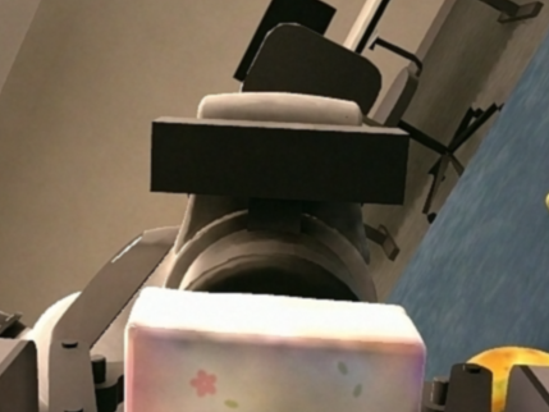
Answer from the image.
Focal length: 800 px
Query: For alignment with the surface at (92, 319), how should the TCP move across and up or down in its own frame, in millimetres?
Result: left by 88 / down by 67
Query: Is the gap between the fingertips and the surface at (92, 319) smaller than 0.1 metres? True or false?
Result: false
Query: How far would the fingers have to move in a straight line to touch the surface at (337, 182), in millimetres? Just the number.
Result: 142
